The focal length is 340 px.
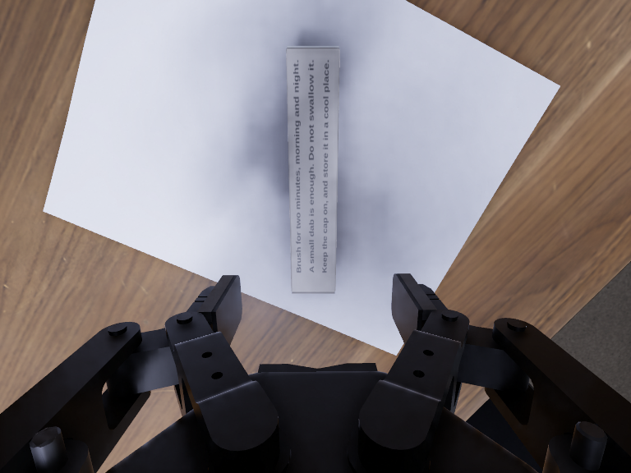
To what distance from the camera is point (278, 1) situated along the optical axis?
201 millimetres

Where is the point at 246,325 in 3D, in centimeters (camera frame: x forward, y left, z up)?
(26.5, 5.4, -7.0)

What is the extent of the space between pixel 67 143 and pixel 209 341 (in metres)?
0.211

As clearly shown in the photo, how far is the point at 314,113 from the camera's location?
0.615 ft

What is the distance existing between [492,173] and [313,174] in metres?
0.126

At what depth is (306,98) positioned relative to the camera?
18.5 centimetres

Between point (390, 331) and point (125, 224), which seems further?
point (390, 331)

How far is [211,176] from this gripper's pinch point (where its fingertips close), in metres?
0.123

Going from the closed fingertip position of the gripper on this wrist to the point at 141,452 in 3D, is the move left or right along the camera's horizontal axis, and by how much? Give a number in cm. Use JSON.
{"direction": "left", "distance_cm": 3.3}

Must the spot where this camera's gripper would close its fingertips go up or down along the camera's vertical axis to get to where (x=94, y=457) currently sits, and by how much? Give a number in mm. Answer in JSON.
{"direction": "down", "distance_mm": 29}

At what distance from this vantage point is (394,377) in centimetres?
7.5

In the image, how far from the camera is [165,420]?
11.41 inches

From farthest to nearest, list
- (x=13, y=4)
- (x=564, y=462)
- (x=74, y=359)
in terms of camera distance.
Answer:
1. (x=13, y=4)
2. (x=74, y=359)
3. (x=564, y=462)

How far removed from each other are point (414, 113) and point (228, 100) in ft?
0.394

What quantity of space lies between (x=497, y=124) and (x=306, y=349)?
0.212 meters

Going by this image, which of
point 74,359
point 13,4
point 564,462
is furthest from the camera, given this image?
point 13,4

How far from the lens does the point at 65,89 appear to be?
0.217 m

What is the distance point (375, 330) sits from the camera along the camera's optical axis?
262 millimetres

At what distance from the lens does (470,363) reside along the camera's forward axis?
0.105m

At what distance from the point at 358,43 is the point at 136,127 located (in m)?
0.151

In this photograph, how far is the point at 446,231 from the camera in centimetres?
24.1

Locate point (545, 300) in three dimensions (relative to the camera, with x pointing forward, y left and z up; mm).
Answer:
(259, -177, -49)

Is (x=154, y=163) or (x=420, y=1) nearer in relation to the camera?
(x=420, y=1)

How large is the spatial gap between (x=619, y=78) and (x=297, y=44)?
20.7 centimetres

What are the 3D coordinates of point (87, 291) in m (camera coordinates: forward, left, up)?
(0.256, 0.173, -0.042)

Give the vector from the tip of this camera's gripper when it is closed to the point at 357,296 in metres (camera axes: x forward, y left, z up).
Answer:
(0.099, -0.031, -0.019)
